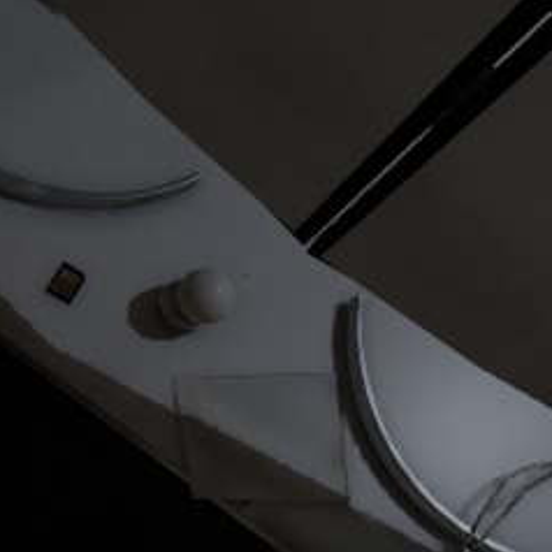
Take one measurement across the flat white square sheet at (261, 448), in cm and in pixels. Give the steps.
Real size ~ 11.1 cm
Edge pixels: (259, 375), (264, 500)
Size in the image = sqrt((264 - 259)**2 + (500 - 375)**2) = 125 px
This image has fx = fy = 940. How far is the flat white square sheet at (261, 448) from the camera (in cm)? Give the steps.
Depth = focal length * real size / size in the image = 940 * 11.1 / 125 = 83.5 cm
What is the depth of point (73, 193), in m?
0.80
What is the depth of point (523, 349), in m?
0.61
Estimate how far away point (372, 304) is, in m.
0.91
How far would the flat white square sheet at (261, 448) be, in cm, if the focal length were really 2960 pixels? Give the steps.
Depth = focal length * real size / size in the image = 2960 * 11.1 / 125 = 262.8 cm
